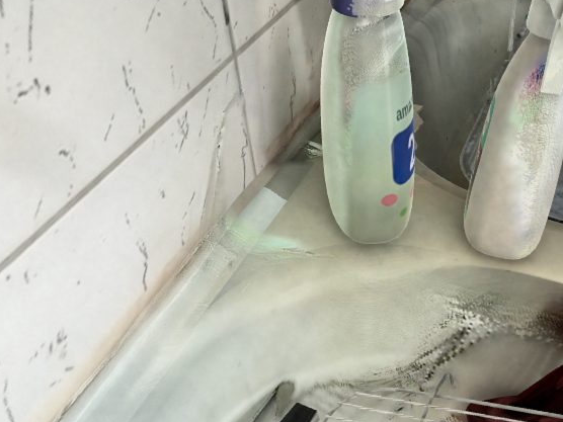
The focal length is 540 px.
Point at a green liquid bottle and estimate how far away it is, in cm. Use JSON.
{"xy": [363, 56], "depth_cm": 35.7}
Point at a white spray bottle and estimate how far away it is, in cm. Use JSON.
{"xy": [512, 181], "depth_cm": 37.4}
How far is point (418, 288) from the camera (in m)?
0.44
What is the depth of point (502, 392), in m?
0.45
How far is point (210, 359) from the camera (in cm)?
40.6
